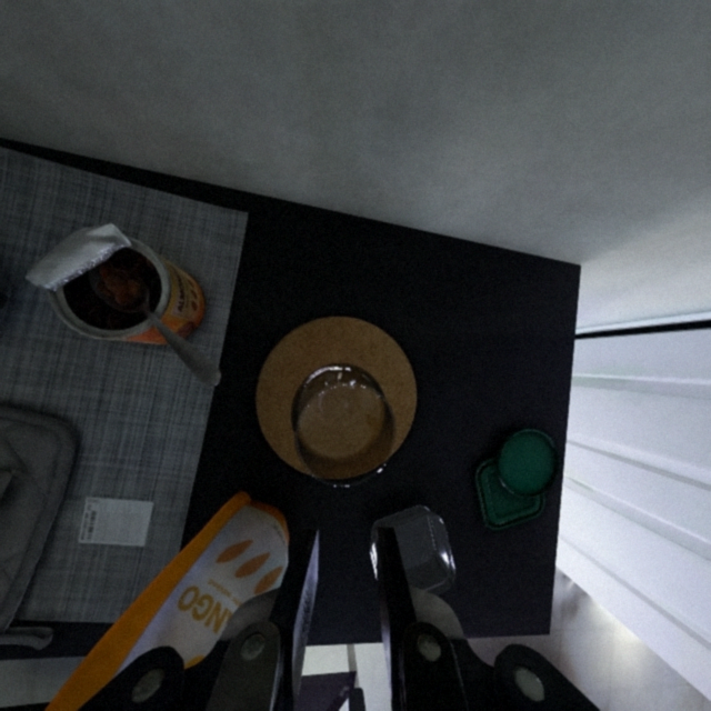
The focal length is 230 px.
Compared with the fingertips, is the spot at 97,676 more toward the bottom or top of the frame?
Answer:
Bottom.
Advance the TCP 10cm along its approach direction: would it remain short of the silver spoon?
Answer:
No.
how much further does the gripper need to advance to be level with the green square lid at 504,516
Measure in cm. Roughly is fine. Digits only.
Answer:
20
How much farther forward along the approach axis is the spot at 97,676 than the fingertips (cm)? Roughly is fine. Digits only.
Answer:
1
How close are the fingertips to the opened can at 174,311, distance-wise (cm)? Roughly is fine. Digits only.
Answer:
22
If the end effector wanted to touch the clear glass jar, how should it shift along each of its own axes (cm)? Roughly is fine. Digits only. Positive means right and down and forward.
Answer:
[-1, -1, +16]
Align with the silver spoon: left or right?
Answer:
left
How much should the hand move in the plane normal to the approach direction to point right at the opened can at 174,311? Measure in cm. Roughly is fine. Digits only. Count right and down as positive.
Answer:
[-16, -12]
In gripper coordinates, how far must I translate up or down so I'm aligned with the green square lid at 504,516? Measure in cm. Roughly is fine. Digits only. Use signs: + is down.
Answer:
+11
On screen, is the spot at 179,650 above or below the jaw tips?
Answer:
Below.
